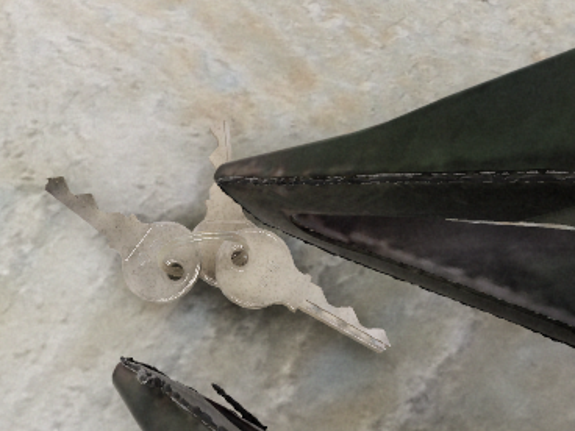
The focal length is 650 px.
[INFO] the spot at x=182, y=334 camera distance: 0.14 m
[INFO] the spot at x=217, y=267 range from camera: 0.14 m
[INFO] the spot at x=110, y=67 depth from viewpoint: 0.16 m
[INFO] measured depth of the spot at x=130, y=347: 0.14 m
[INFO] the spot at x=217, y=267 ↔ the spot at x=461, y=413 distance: 0.06 m
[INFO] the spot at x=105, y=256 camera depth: 0.14 m
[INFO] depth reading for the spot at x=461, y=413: 0.15 m
